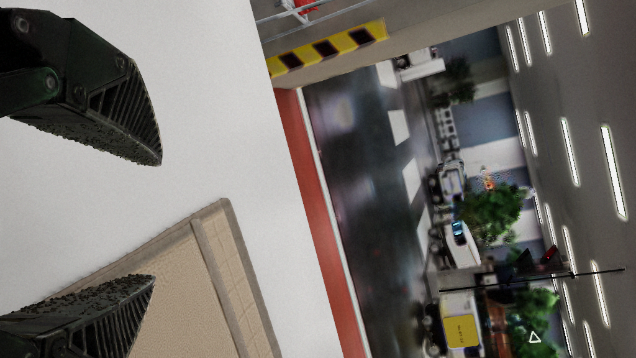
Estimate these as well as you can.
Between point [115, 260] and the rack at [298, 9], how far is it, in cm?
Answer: 164.7 cm
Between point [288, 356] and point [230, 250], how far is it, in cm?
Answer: 16.1 cm
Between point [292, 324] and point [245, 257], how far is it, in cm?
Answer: 12.8 cm
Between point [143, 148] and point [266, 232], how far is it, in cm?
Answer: 36.6 cm
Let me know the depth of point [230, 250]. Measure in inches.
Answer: 17.5 in
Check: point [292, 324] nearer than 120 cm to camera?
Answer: Yes
